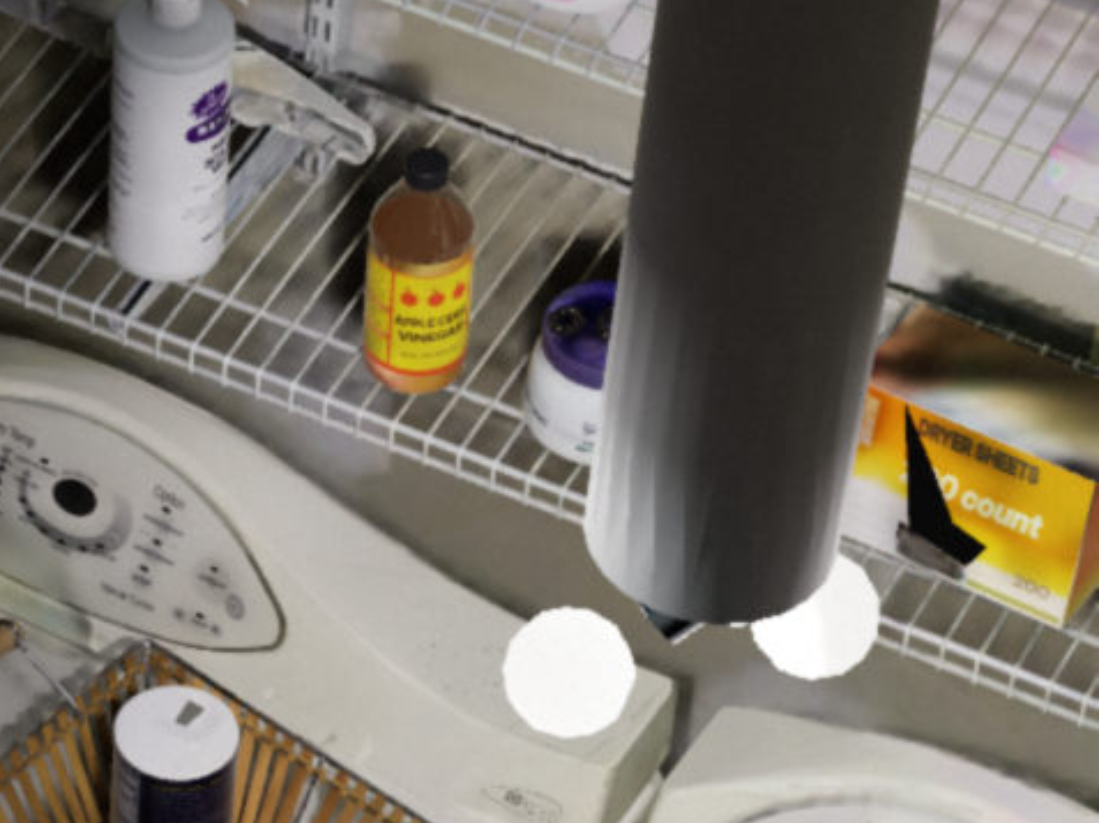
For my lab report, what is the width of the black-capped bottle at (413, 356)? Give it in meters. 0.07 m.
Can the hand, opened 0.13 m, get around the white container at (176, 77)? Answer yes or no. Yes.
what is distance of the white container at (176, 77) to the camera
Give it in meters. 4.44 m.
